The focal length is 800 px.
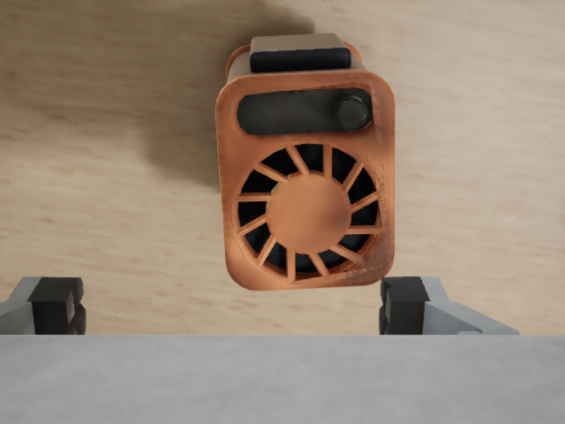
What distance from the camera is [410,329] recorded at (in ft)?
0.636

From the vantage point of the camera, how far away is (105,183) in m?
0.356

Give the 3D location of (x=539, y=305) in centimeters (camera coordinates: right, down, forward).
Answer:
(12.3, 4.4, 38.1)

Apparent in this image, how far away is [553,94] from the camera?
13.73 inches

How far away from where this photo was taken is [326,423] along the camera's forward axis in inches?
5.11

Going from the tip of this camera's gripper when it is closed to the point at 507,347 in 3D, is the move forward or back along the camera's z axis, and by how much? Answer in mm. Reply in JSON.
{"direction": "back", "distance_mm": 60}

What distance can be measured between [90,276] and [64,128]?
2.77 inches

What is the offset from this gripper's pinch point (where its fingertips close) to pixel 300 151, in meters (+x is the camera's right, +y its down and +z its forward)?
(0.019, -0.043, 0.056)

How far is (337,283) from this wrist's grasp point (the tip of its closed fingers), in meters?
0.070

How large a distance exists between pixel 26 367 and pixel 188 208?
21.8cm

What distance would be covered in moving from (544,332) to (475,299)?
39mm

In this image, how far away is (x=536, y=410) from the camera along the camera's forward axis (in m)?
0.134

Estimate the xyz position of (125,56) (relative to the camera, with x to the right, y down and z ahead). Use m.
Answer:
(-0.067, -0.066, 0.339)

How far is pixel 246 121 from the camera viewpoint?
257mm

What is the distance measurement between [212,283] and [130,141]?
0.250 feet

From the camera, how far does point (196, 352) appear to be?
0.150 metres

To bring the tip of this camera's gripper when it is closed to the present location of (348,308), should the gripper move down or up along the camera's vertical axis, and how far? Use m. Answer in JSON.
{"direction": "down", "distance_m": 0.023}

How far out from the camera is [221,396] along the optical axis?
13.7cm

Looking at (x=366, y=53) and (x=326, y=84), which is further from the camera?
(x=366, y=53)

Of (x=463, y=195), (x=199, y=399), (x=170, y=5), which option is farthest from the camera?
(x=463, y=195)

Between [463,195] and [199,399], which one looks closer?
[199,399]

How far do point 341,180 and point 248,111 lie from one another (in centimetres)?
4.0

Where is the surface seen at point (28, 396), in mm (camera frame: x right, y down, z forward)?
(-44, 32, 136)

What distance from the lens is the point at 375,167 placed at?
0.261 m

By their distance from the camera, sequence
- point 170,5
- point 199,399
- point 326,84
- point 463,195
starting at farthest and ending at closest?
point 463,195, point 170,5, point 326,84, point 199,399

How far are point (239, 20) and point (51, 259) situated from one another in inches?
5.48

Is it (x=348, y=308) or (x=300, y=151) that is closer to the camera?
(x=300, y=151)
